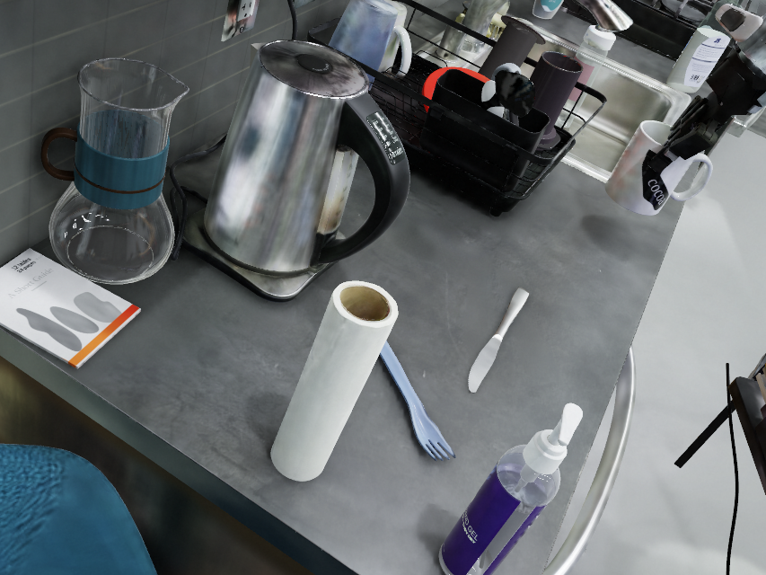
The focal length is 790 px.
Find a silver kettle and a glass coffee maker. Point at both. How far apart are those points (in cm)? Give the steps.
Silver kettle: pixel (293, 127), depth ≈ 78.5 cm
Glass coffee maker: pixel (123, 235), depth ≈ 79.9 cm
Difference in the image plane ≈ 20.1 cm
Depth difference = 79.9 - 78.5 = 1.4 cm
Total distance = √(difference in the image plane² + depth difference²) = √(20.1² + 1.4²) = 20.1 cm
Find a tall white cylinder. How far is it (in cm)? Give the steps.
Position in the image: (339, 367)
Opposite edges: (303, 368), (360, 394)
Size in the image = √((360 - 303)² + (394 - 368)²) = 63 px
Real size ≈ 5.1 cm
Distance from the camera = focal length × real size / size in the image = 790 × 5.1 / 63 = 64.0 cm
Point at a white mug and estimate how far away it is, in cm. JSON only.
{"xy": [623, 189], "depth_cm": 112.6}
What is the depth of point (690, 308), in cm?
268.1
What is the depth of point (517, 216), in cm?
115.5
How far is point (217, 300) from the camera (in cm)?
86.7
